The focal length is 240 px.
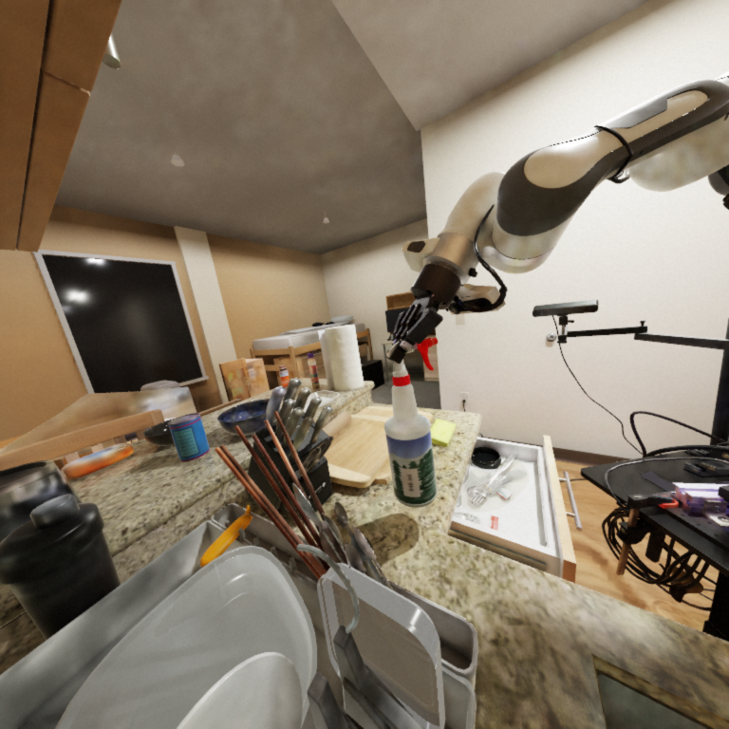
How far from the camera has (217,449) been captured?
295 mm

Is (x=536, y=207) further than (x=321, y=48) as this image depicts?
No

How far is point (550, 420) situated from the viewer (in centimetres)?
179.9

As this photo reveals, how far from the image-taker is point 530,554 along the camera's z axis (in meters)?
0.489

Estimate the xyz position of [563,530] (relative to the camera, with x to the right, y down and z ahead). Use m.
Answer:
(0.401, 0.334, 0.483)

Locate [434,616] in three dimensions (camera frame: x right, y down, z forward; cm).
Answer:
(8.3, 29.8, 28.3)

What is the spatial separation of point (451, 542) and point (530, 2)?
2180mm

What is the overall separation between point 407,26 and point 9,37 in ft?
5.851

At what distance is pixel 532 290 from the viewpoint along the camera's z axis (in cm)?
166.5

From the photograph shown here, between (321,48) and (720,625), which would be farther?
(321,48)

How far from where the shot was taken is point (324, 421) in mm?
503

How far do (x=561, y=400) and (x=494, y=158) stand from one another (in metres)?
1.737

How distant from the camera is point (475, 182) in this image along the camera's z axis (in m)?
0.406

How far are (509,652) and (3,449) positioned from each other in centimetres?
177.4

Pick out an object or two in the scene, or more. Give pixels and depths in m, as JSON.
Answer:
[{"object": "chopstick", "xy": [296, 503], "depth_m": 0.321}, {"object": "spray bottle", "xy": [409, 442], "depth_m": 0.419}, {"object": "black lidded container", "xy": [81, 570], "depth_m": 0.330}]

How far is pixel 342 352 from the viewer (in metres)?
1.014

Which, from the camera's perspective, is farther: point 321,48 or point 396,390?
point 321,48

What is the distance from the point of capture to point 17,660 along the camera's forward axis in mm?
345
